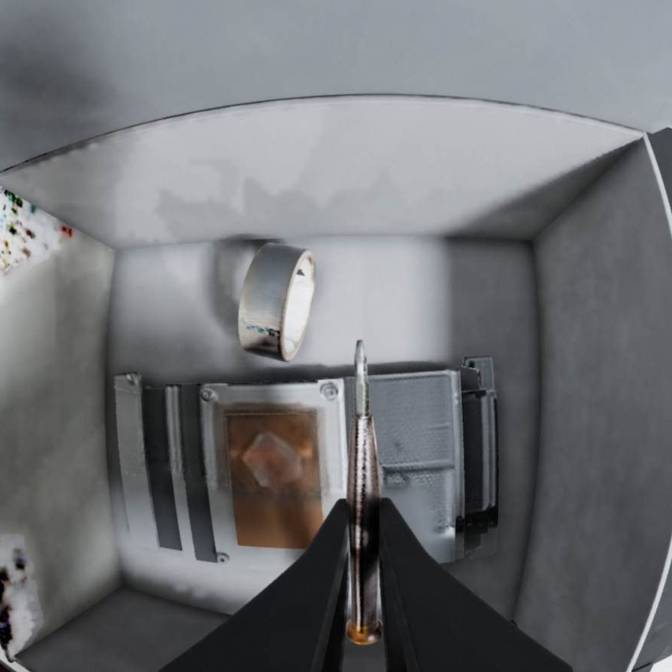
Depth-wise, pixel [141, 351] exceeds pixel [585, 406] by 6 cm.
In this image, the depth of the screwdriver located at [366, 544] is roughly 9 cm.
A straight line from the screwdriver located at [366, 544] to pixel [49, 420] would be 15 cm long.
